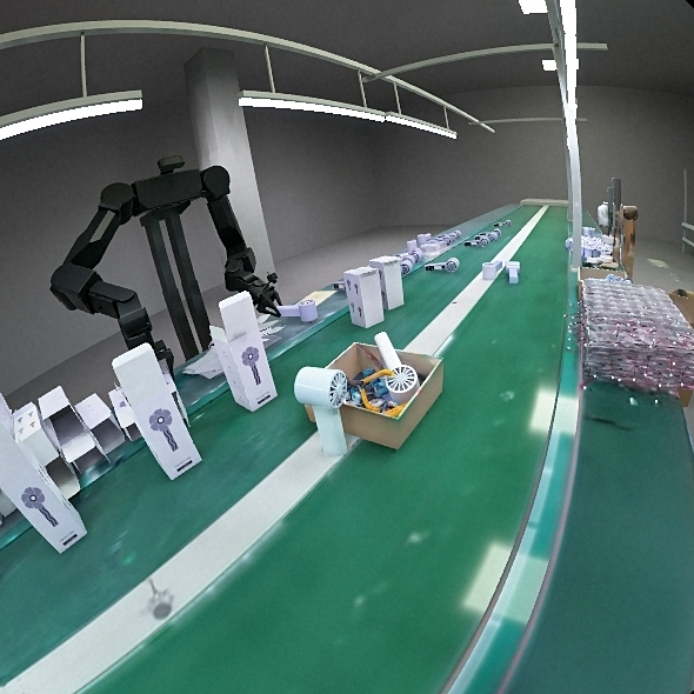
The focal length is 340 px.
I wonder if the light blue fan at (x=325, y=402) is further away from the camera than the white carton at (x=371, y=299). Return a boolean.
false

Is the separation between the surface at (x=186, y=251) and the camera under 3 metres? Return a boolean.
true

How far from the camera would you say the brown box at (x=386, y=428) is (m)? Roughly is fine.
0.51

What depth does the camera see the surface at (x=42, y=505) at (m)? Roughly is fine.
0.33

Please determine how far apart the light blue fan at (x=325, y=402) and the brown box at (x=386, y=428) are. I need it in m. Roughly is fine.
0.12

